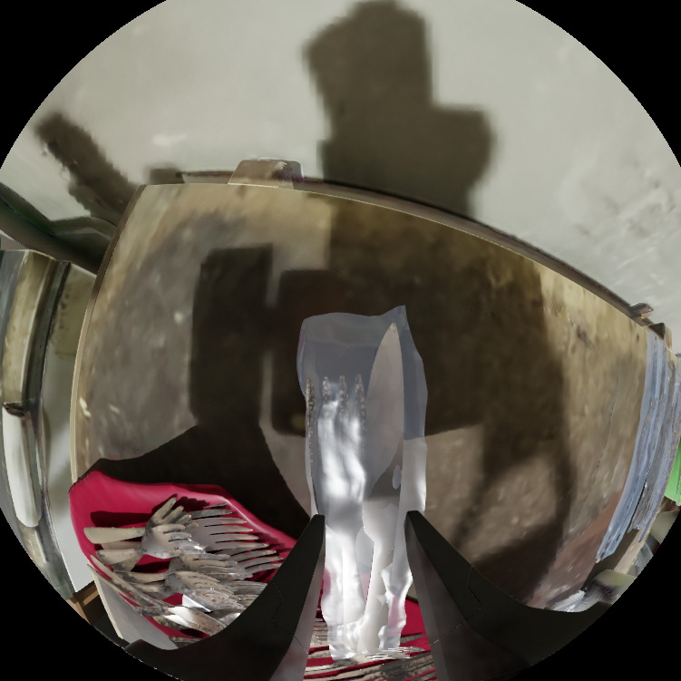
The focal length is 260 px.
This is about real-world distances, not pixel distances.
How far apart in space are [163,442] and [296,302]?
0.360 feet

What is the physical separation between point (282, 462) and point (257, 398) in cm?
3.4

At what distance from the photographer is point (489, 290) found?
0.13 m

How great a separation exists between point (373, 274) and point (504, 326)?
7.9 cm

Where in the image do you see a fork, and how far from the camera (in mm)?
(157,548), 94 mm

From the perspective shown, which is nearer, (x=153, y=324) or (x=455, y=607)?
(x=455, y=607)

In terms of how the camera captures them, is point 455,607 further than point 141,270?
No

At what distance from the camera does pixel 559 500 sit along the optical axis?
113mm

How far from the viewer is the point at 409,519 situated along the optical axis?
0.254 feet

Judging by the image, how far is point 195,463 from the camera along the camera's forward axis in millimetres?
116

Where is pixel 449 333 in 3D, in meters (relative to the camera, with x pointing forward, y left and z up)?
(0.125, -0.055, 0.004)

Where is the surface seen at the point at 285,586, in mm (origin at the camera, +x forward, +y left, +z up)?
(47, 15, -65)

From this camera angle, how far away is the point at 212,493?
87 mm

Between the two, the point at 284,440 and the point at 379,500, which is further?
the point at 284,440

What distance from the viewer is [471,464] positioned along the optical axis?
4.61 inches

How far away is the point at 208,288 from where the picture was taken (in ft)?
0.41

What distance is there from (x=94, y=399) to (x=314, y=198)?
0.634ft

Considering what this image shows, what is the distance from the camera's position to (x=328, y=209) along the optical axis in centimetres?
13.2
